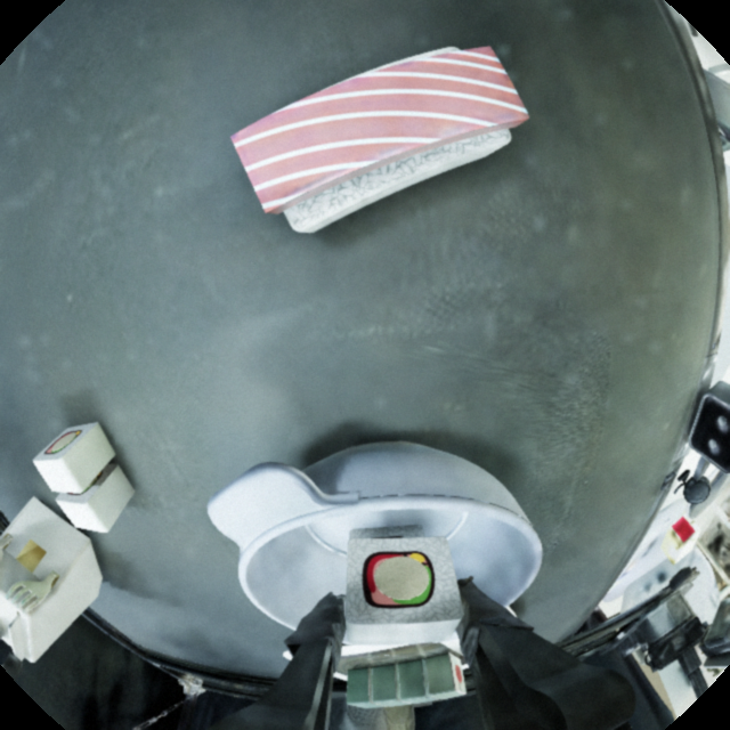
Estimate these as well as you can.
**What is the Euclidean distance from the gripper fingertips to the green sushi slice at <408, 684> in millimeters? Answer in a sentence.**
Distance from the claw tips to the green sushi slice at <408, 684> is estimated at 176 millimetres.

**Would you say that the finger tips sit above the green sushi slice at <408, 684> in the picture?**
Yes.

